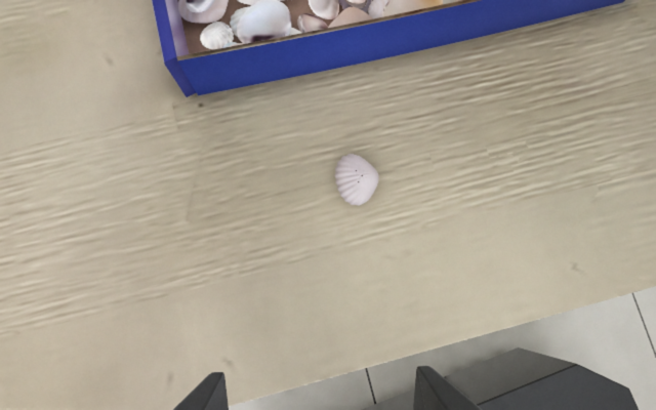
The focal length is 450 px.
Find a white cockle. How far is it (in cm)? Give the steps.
Position in the image: (211, 37)
Opposite edges: (202, 44), (229, 27)
Size in the image = √((229 - 202)² + (44 - 27)²) = 32 px
Real size ≈ 1.8 cm
Depth = focal length · real size / size in the image = 450 · 1.8 / 32 = 25.3 cm
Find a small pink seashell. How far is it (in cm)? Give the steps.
Position in the image: (359, 187)
Opposite edges: (337, 162), (370, 195)
Size in the image = √((370 - 337)² + (195 - 162)²) = 47 px
Real size ≈ 2.6 cm
Depth = focal length · real size / size in the image = 450 · 2.6 / 47 = 24.9 cm
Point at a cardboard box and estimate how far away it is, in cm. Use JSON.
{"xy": [332, 52], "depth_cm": 23.9}
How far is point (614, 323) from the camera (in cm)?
97.0
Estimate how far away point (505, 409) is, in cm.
69.4
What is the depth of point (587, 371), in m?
0.709
